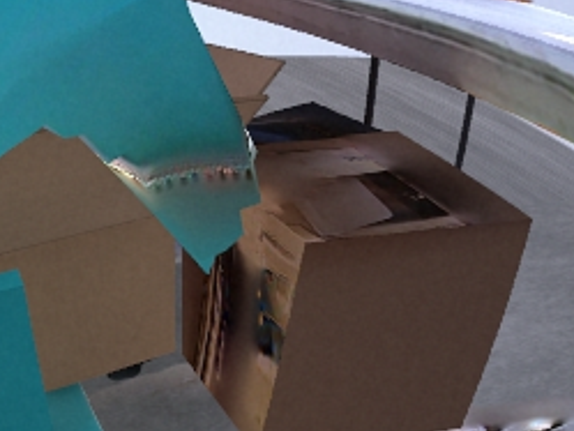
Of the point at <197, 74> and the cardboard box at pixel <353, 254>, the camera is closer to the point at <197, 74>.
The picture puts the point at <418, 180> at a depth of 87.3cm.
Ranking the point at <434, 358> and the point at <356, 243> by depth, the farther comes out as the point at <434, 358>.
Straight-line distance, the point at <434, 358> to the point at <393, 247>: 23.8cm.
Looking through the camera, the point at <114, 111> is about 21.7cm away.
